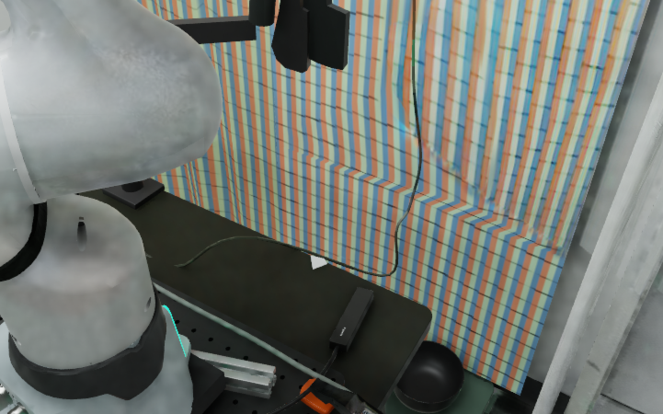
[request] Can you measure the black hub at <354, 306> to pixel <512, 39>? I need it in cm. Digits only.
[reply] 59.0
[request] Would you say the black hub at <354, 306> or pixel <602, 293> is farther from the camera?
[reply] pixel <602, 293>
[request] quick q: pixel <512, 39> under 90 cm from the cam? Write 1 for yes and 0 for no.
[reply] 0
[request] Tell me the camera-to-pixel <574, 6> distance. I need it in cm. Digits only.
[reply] 100.1
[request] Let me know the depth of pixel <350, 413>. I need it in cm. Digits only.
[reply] 65.4
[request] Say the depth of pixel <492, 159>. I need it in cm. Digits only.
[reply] 125.4
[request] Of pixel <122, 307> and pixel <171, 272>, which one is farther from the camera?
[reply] pixel <171, 272>
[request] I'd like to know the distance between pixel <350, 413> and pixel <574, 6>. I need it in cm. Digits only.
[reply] 74.4
